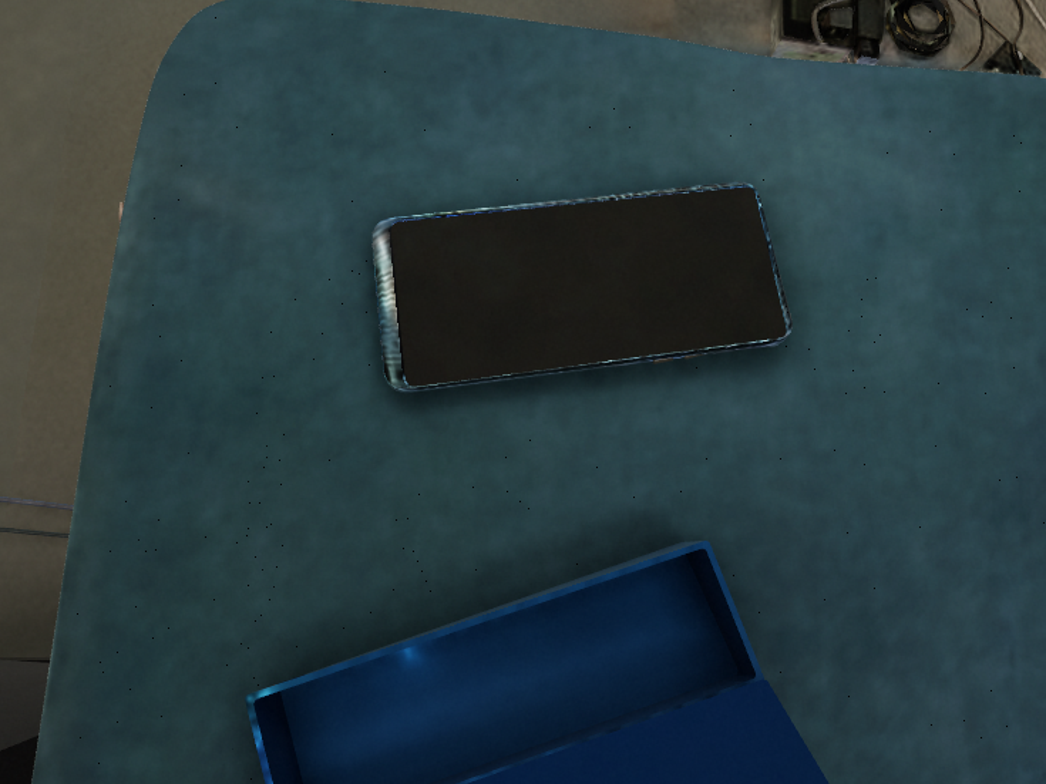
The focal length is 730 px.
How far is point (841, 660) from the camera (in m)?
0.292
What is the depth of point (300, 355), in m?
0.291
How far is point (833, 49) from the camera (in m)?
1.169
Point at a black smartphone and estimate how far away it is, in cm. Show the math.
Pixel: (639, 309)
Edges: (378, 307), (776, 260)
Apparent span = sqrt((776 - 378)^2 + (307 - 260)^2) = 401 px
True span: about 16.6 cm
Depth = focal length * true span / apparent span = 730 * 16.6 / 401 = 30.2 cm
